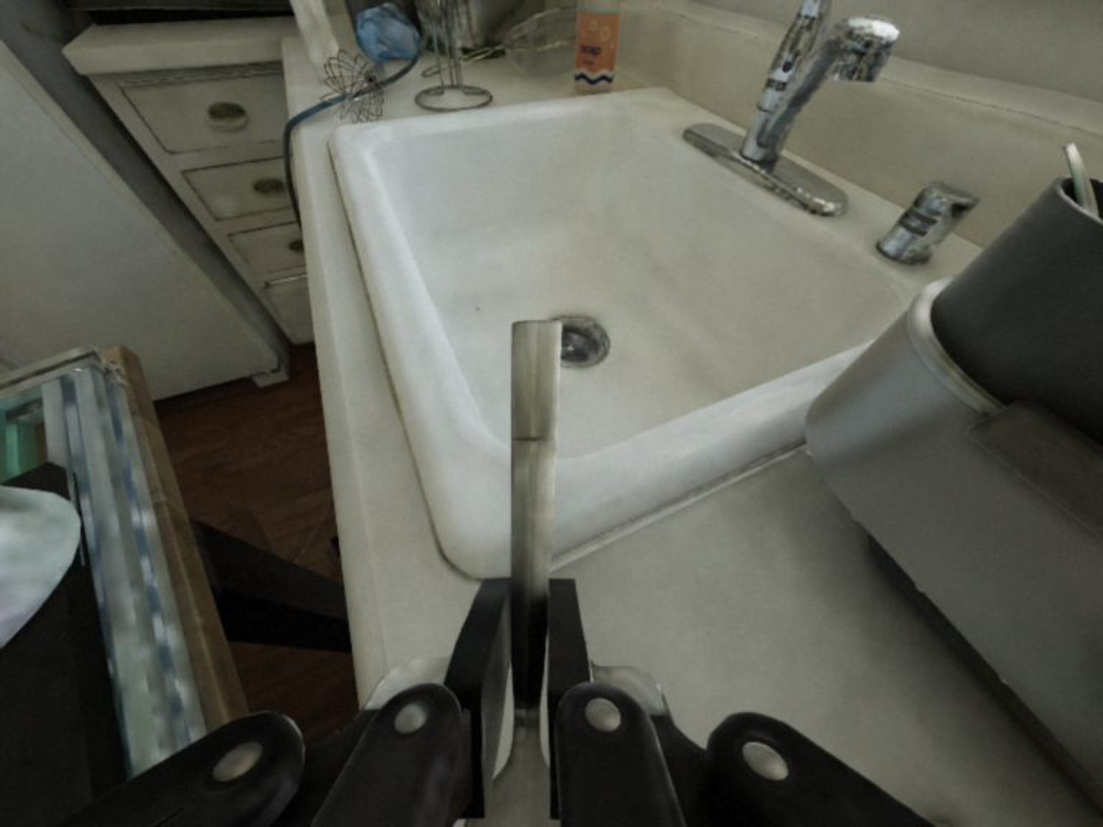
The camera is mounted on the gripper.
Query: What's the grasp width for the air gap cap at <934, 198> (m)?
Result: Roughly 0.042 metres.
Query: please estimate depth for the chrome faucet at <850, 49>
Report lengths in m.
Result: Roughly 0.209 metres.
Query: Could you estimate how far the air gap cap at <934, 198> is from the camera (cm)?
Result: Roughly 30.3 centimetres.
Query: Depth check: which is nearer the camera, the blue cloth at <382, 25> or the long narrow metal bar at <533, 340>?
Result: The long narrow metal bar.
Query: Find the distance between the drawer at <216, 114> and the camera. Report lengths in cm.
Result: Roughly 89.3 centimetres.
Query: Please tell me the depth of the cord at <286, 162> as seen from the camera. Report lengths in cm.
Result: Roughly 54.0 centimetres.
